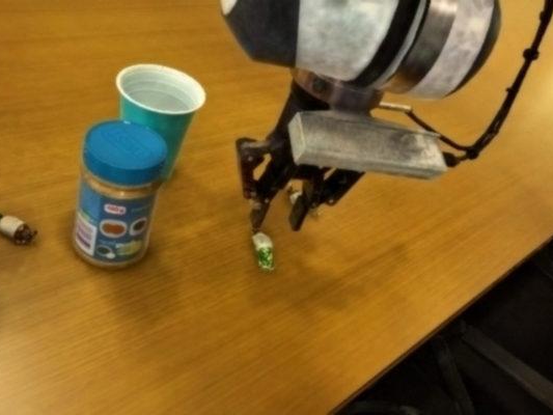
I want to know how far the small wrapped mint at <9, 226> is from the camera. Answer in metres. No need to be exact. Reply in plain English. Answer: By my estimate, the small wrapped mint at <9, 226> is 0.53 metres from the camera.
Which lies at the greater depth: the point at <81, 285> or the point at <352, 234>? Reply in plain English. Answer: Between the point at <81, 285> and the point at <352, 234>, the object deeper in the scene is the point at <352, 234>.
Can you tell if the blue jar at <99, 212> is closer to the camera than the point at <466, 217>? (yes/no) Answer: yes
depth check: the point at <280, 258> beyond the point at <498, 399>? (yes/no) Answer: no
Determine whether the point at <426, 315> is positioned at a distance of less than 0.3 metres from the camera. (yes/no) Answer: no
